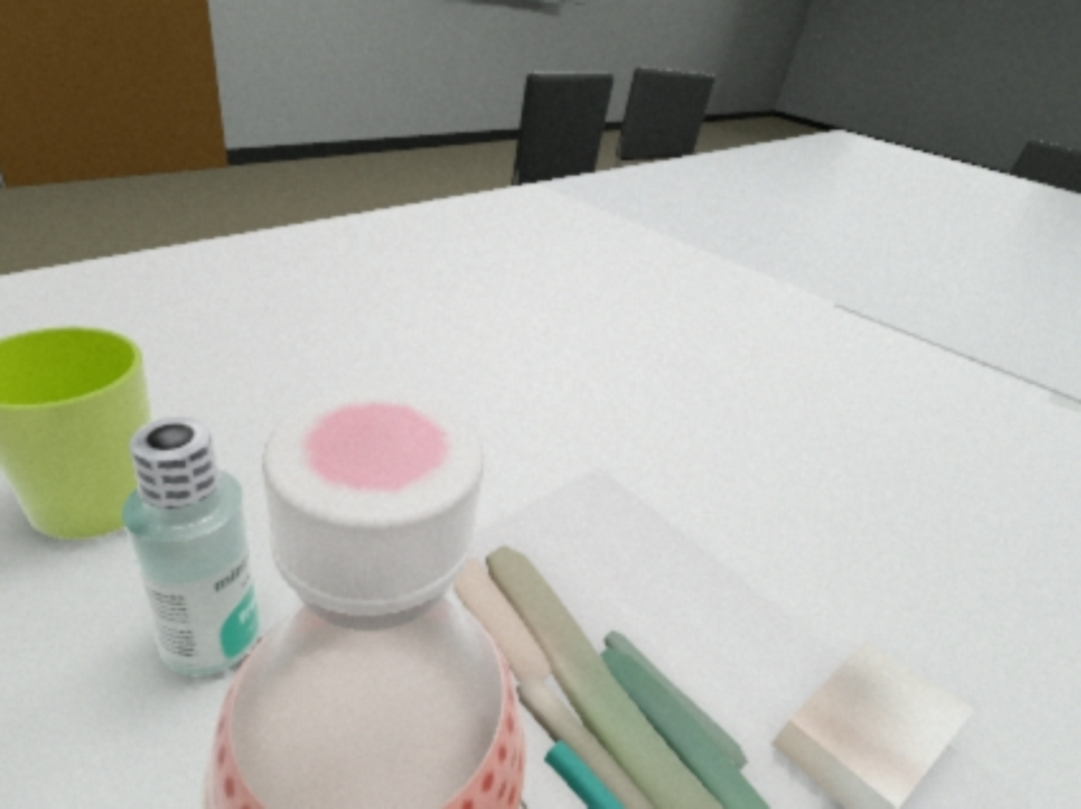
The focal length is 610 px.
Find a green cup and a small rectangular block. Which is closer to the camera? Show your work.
Green cup: at (21, 382), depth ~ 31.0 cm
Small rectangular block: at (894, 733), depth ~ 27.6 cm
Compare the depths: 27.6 < 31.0
Closer to the camera: small rectangular block
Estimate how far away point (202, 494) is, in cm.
22.5
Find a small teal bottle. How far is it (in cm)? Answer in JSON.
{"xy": [192, 548], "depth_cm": 22.6}
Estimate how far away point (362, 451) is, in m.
0.084
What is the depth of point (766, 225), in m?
1.038
